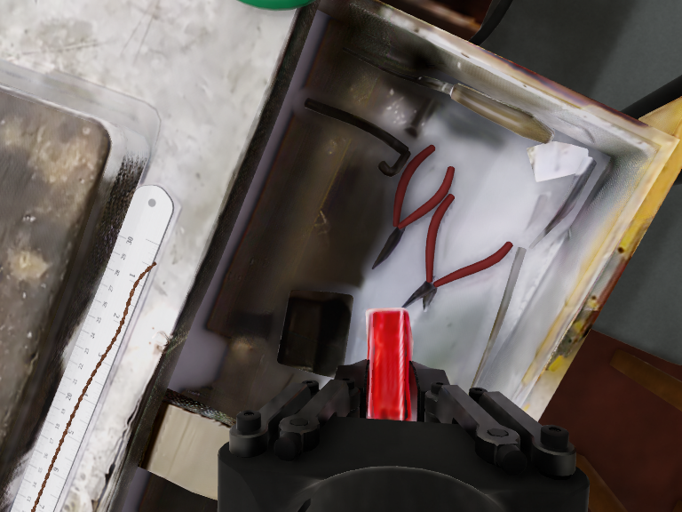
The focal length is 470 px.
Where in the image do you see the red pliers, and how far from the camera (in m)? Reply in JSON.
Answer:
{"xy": [437, 198], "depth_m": 0.469}

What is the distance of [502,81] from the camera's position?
1.339 ft

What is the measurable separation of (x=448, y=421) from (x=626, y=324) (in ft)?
2.628

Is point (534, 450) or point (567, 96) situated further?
point (567, 96)

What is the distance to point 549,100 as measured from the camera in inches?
15.70

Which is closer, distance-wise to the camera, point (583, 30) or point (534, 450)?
point (534, 450)

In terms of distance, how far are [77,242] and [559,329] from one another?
353 mm

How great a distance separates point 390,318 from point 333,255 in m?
0.259

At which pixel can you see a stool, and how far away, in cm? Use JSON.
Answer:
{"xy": [661, 380], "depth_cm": 86.4}

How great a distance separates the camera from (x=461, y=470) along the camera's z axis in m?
0.116

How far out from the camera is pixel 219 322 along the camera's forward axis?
0.495 metres

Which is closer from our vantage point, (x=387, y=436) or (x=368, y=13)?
(x=387, y=436)

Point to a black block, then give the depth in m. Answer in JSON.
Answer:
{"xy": [318, 354], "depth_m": 0.482}

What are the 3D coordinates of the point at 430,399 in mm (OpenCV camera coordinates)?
(31, 50, 164)

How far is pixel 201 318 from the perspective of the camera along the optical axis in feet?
1.623

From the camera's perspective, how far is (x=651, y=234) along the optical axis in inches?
31.31

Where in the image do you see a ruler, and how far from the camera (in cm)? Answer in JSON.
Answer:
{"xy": [145, 225], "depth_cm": 26.5}

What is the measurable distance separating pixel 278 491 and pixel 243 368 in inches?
15.98

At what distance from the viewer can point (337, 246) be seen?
485mm

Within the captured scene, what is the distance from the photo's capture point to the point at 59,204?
0.243m

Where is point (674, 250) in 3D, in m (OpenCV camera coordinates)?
(0.558, -0.010, 0.791)
